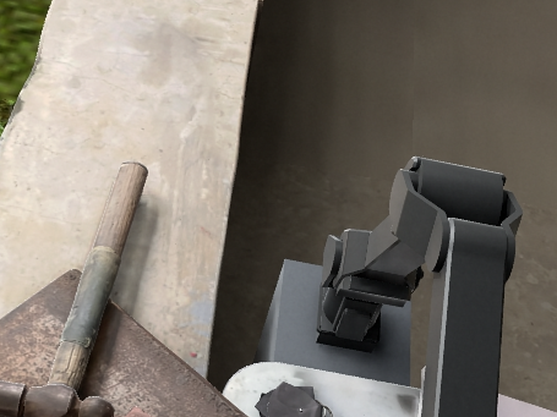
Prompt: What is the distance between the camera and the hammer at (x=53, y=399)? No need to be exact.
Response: 97 centimetres

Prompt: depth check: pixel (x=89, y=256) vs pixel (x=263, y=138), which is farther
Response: pixel (x=263, y=138)

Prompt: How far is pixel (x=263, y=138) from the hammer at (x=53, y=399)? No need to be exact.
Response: 146 centimetres

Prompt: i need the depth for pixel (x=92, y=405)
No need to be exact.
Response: 98 centimetres

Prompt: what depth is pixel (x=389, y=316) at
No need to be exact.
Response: 119 centimetres

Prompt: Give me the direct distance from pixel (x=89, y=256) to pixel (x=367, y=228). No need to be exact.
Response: 123 centimetres

